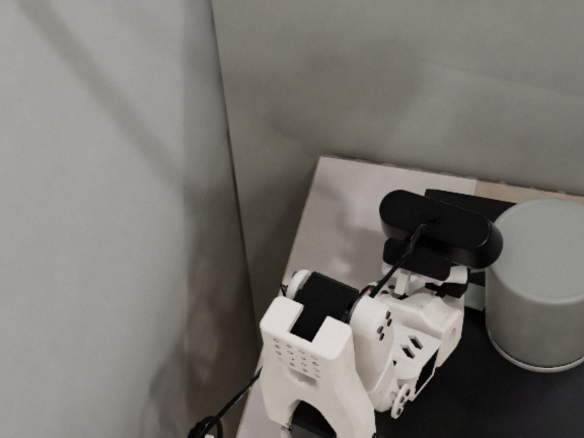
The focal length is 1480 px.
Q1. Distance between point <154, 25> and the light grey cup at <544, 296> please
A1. I get 32 cm.

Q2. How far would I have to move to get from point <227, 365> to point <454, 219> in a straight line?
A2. Estimated: 45 cm.

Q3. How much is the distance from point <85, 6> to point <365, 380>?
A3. Straight line: 28 cm.

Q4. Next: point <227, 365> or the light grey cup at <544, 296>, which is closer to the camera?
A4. It looks like the light grey cup at <544, 296> is nearer.

